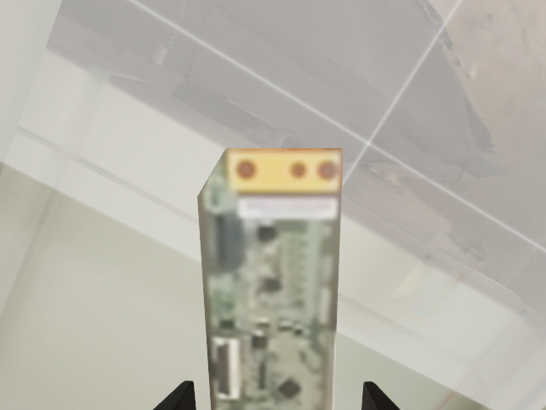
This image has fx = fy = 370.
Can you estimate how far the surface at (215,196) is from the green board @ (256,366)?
2.2 inches.

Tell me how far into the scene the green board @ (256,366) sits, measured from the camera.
4.6 inches.

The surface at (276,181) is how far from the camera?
3.9 inches.

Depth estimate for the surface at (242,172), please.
3.8 inches.

